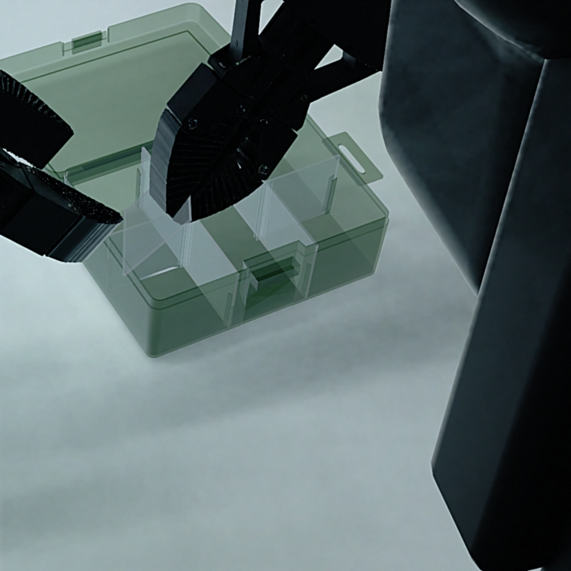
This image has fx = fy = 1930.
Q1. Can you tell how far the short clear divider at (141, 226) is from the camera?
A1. Roughly 98.0 cm

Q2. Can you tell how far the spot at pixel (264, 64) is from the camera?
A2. Roughly 94.3 cm

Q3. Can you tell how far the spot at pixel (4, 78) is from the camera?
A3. Roughly 94.9 cm

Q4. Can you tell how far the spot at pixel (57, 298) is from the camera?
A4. Roughly 110.9 cm

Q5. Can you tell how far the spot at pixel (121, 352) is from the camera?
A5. Roughly 108.7 cm

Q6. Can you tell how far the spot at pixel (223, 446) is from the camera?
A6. Roughly 105.1 cm

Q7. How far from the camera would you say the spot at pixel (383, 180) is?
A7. Roughly 120.3 cm

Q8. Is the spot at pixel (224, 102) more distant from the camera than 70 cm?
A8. Yes

